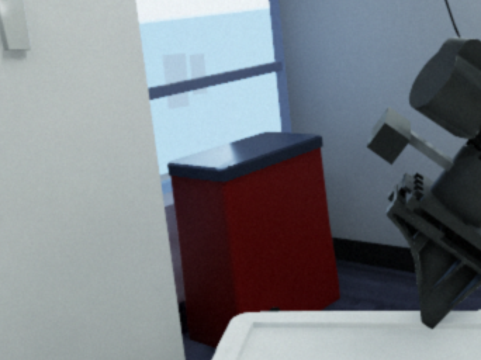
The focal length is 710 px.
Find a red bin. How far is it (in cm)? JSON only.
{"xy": [272, 262], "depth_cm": 235.2}
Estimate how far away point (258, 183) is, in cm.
227.5
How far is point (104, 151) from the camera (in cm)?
173.3
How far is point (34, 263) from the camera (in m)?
1.604
